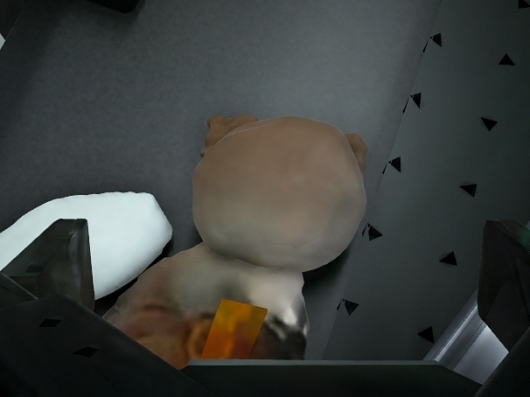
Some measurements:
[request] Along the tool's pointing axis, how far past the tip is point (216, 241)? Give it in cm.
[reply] 3.6
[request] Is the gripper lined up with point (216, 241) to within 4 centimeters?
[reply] Yes.
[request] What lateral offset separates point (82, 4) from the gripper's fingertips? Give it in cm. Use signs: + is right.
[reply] -7.2
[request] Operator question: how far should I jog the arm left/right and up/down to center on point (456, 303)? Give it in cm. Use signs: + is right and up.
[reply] [5.7, -3.5]
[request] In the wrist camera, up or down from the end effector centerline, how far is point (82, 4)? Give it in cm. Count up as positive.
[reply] 5.9
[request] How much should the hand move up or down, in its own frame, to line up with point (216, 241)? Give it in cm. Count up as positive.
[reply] -1.1
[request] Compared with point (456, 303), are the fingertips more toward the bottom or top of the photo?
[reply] Top.
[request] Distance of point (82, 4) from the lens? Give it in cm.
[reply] 25.3
